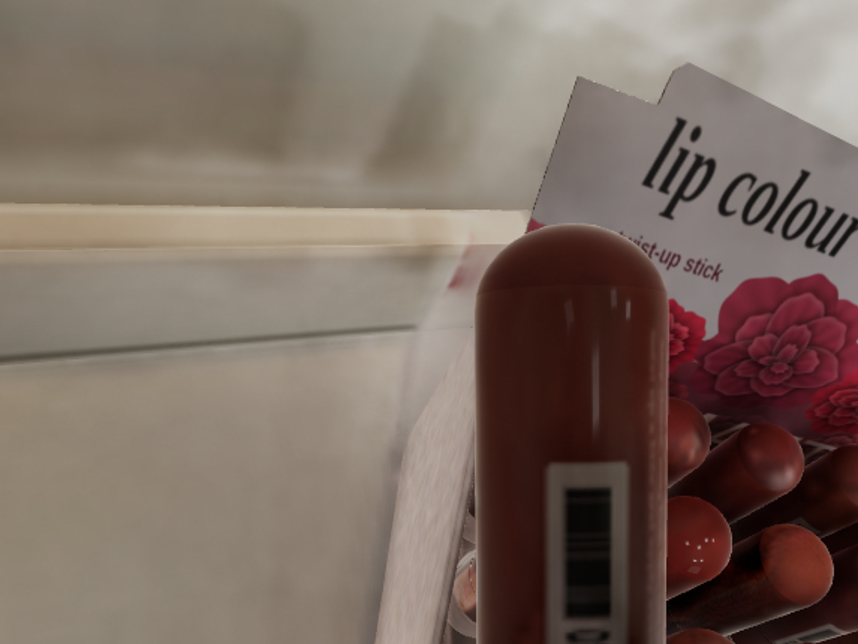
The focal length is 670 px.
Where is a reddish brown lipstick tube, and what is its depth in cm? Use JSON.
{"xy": [572, 517], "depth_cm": 6.6}
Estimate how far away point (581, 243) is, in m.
0.067
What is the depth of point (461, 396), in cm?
16.9
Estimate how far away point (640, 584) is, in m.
0.069
